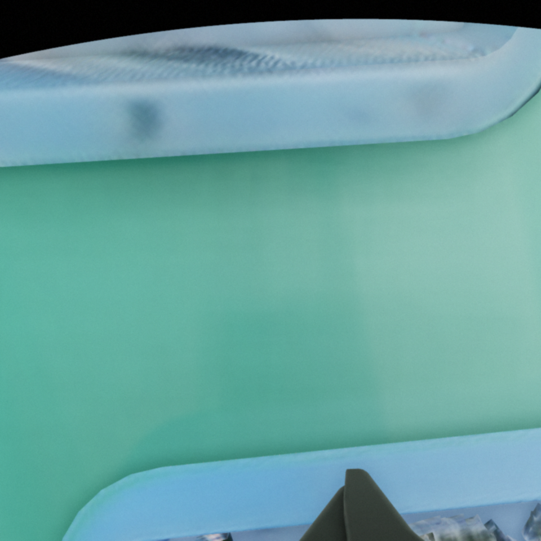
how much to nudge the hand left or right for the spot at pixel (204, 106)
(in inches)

Left by 1 inch

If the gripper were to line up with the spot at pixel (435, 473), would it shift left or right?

Right

